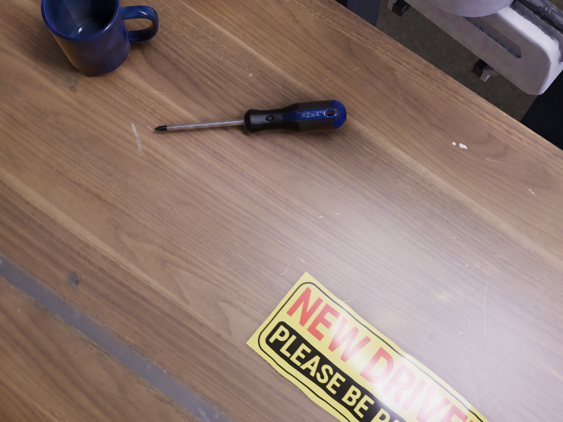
Depth to the dark blue cup at pixel [92, 24], please. Use a full sentence.
The dark blue cup at pixel [92, 24] sits 106.1cm from the camera.
Range to the yellow bumper sticker at pixel [309, 329]? Use a full sentence.
Relative to the camera, the yellow bumper sticker at pixel [309, 329] sits at a depth of 96.8cm.
Quick one: depth of the spot at pixel [424, 39]? Use a full sentence.
The spot at pixel [424, 39] appears at a camera distance of 201.1cm.
What's the range from the camera to the spot at pixel [130, 359]? Use a full sentence.
In this image, the depth of the spot at pixel [130, 359] is roughly 96.6cm.
Estimate depth: the spot at pixel [204, 334]. Use a full sentence.
The spot at pixel [204, 334] appears at a camera distance of 97.2cm.
Estimate, in the real 3D scene, the distance from the spot at pixel [59, 264] to the yellow bumper sticker at pixel [309, 329]. Use a full sentence.
The distance separating the spot at pixel [59, 264] and the yellow bumper sticker at pixel [309, 329] is roughly 28.0cm.
